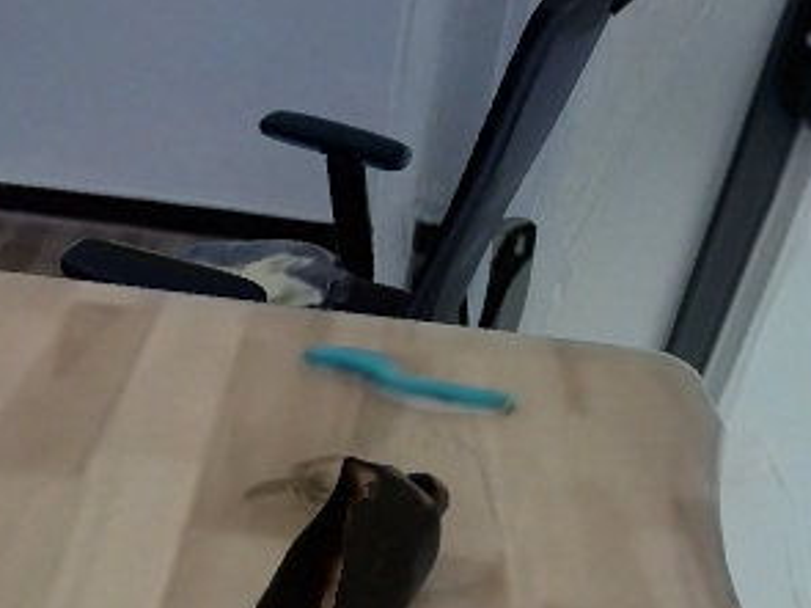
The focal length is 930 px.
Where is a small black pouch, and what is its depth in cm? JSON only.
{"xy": [383, 562], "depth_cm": 51.9}
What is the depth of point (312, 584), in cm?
50.0
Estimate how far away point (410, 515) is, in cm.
54.1
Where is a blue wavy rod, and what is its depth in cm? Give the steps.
Pixel: (369, 367)
Endpoints: (308, 350), (502, 415)
Size in pixels = √((502 − 308)² + (415 − 350)²) = 205 px
Real size ≈ 17.4 cm
Distance = focal length × real size / size in pixels = 930 × 17.4 / 205 = 78.9 cm
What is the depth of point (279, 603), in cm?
51.6
